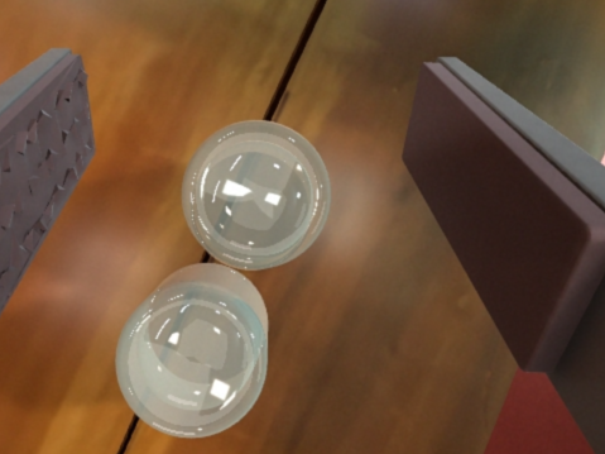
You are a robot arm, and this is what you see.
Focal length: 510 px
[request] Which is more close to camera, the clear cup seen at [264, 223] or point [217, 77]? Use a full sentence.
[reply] Of the clear cup seen at [264, 223] and point [217, 77], the one in front from the camera's view is the clear cup seen at [264, 223].
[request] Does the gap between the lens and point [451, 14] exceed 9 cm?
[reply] Yes.
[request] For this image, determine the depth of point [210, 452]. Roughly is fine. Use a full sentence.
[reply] The image puts point [210, 452] at a depth of 20 cm.
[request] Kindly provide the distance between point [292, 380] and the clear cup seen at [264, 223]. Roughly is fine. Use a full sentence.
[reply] The clear cup seen at [264, 223] lies at a distance from point [292, 380] of about 9 cm.
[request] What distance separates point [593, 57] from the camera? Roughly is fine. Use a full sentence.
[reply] The distance from the camera to point [593, 57] is 22 cm.
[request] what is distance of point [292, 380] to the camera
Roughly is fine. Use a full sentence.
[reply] The distance from the camera to point [292, 380] comes out to 20 cm.
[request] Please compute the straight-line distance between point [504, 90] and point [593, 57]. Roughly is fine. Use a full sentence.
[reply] Point [504, 90] and point [593, 57] sit about 4 cm from each other.
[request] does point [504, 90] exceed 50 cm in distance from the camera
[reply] No.
